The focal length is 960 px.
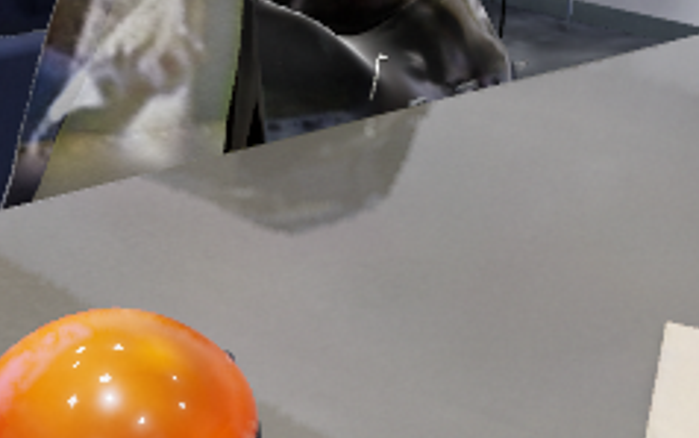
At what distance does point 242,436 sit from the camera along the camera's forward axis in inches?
11.46

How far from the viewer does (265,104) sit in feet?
2.773

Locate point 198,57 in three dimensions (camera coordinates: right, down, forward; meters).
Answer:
(-0.138, -0.146, 0.874)

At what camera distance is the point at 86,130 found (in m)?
0.884

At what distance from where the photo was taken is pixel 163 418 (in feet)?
0.895

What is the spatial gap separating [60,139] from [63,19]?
0.110 metres

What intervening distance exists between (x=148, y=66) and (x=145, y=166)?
92 millimetres

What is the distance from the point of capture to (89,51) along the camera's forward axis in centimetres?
86.1

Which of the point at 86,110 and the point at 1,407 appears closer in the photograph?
the point at 1,407

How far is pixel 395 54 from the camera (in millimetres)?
966

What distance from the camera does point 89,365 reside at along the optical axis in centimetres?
27.7

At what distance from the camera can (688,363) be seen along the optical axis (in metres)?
0.530

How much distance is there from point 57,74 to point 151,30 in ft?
0.308

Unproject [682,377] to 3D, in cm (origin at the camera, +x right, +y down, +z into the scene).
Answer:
(17.1, 8.3, 51.6)

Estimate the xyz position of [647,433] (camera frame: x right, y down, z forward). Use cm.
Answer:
(14.0, 10.2, 46.9)

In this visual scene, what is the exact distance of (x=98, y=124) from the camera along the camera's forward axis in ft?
2.892

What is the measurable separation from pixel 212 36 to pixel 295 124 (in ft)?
0.372

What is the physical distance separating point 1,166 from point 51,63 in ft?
3.837

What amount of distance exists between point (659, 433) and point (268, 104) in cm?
47.8
